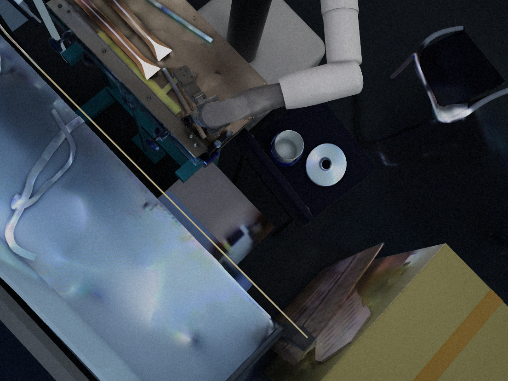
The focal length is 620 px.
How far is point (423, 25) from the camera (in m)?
2.934
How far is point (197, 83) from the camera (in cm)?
179.6
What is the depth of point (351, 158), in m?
2.224
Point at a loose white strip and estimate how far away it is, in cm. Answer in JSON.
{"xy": [23, 199], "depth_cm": 182.9}
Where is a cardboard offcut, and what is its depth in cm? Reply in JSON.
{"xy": [333, 340], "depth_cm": 186.7}
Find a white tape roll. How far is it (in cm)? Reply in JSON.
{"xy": [322, 175], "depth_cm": 217.7}
